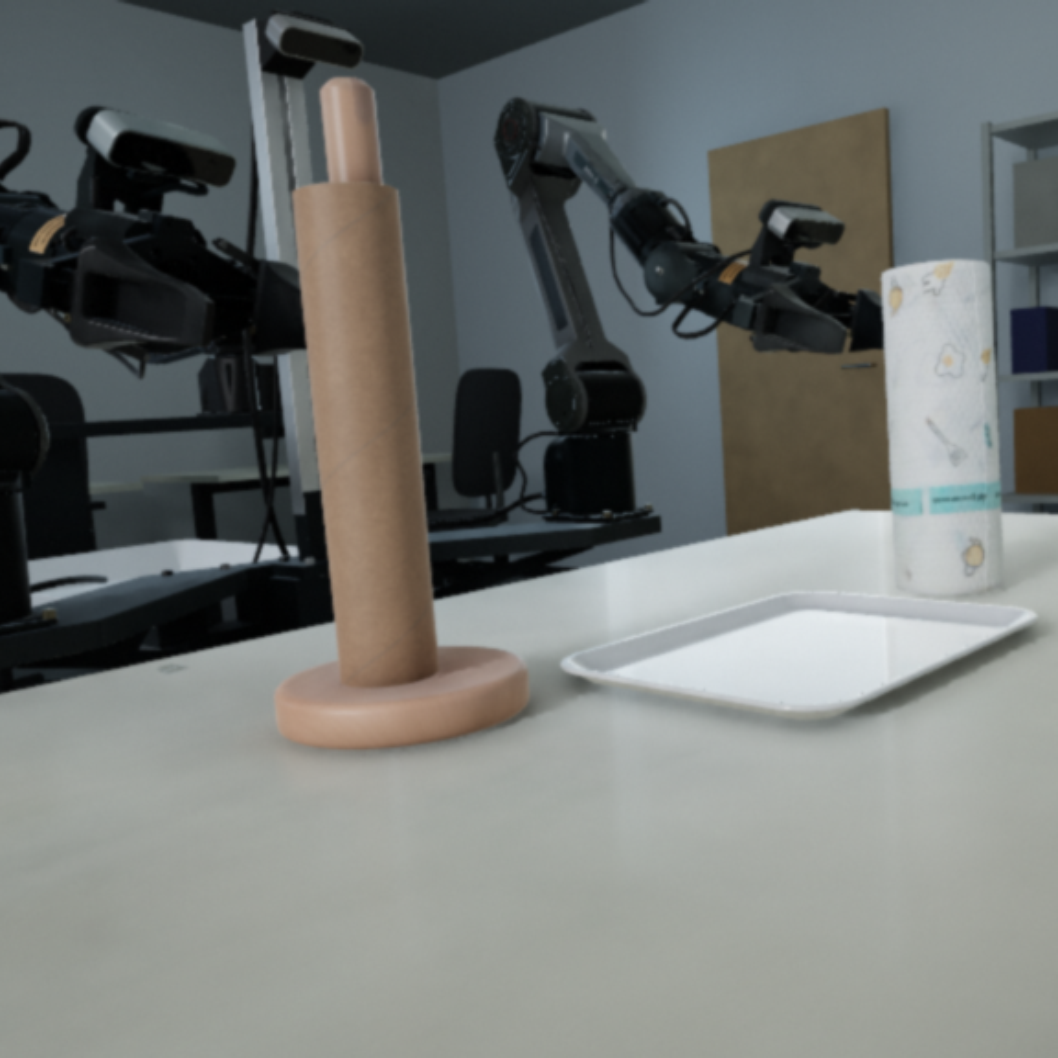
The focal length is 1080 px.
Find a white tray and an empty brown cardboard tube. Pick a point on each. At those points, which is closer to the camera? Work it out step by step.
White tray: at (877, 641), depth ≈ 66.5 cm
Empty brown cardboard tube: at (373, 474), depth ≈ 52.5 cm
Compare the depths: 52.5 < 66.5
Answer: empty brown cardboard tube
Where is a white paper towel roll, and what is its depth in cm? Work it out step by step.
Position in the image: (924, 349)
Opposite edges: (935, 261), (950, 595)
Size in pixels = √((950 - 935)² + (595 - 261)²) = 334 px
Real size ≈ 24.8 cm
Depth = focal length × real size / size in pixels = 1080 × 24.8 / 334 = 80.2 cm
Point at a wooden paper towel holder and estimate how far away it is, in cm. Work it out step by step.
Position in the image: (452, 697)
Opposite edges: (275, 715), (528, 683)
Size in pixels = √((528 - 275)² + (715 - 683)²) = 255 px
Real size ≈ 12.4 cm
Depth = focal length × real size / size in pixels = 1080 × 12.4 / 255 = 52.5 cm
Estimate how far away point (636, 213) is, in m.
1.026
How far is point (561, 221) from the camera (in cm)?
115.7
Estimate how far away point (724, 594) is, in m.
0.876
